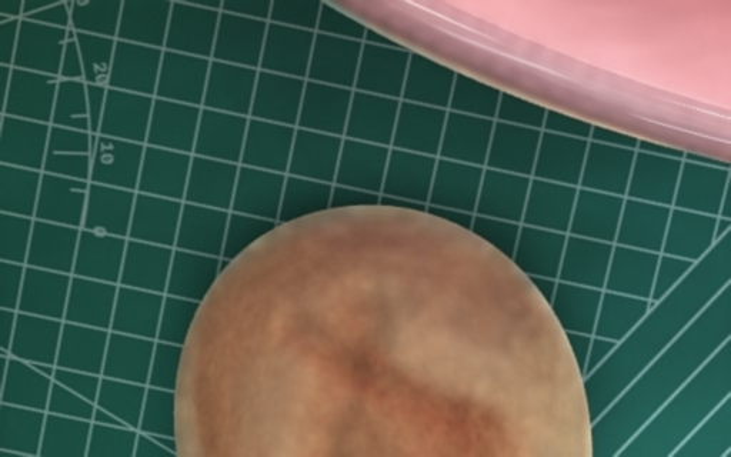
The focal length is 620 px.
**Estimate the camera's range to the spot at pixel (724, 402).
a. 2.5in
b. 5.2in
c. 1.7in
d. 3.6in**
b. 5.2in

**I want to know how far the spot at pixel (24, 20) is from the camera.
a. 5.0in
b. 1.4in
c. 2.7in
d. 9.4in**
a. 5.0in

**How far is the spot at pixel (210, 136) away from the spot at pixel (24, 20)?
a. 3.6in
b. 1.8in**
b. 1.8in

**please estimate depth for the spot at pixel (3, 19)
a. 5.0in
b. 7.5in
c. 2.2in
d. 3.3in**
a. 5.0in

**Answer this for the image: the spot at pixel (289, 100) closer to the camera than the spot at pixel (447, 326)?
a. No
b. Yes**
a. No

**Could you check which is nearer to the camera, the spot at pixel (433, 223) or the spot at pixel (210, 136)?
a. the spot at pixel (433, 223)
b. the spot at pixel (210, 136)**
a. the spot at pixel (433, 223)

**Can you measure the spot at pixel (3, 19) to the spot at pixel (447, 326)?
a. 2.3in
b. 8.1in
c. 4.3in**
c. 4.3in

